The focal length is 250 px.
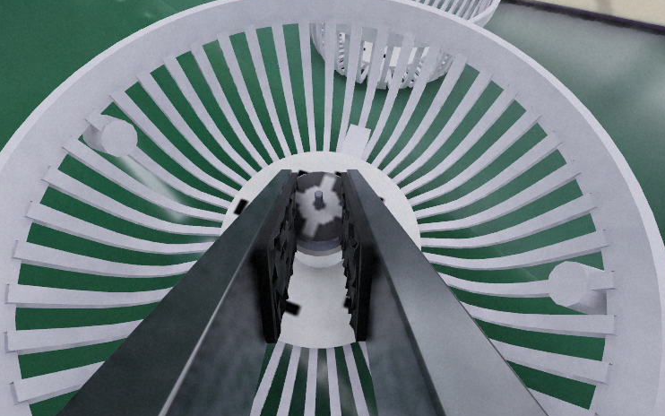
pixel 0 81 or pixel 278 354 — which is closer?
pixel 278 354

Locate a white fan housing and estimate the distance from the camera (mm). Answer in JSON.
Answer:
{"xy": [636, 358], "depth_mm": 51}

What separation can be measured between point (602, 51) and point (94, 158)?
0.417m

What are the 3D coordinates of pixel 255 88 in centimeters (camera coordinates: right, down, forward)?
(-6.8, -10.6, 22.2)

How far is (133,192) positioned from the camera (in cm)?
9.8

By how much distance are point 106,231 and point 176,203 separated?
0.029 metres

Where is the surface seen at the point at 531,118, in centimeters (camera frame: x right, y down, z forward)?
(6.6, -2.9, 8.4)

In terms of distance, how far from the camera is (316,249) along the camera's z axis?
82 mm

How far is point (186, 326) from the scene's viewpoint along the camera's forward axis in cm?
2.5

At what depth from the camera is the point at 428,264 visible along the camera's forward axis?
0.035 metres

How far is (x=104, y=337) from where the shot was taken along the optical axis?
0.242 feet

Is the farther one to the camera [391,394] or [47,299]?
[47,299]

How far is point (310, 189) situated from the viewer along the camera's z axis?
8.2 cm

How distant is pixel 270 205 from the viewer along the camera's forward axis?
0.056 meters

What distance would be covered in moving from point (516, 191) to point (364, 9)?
6.69 inches

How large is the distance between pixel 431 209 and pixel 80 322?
0.207 meters

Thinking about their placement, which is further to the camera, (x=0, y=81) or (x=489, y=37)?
(x=0, y=81)

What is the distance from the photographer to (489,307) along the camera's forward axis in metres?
0.155
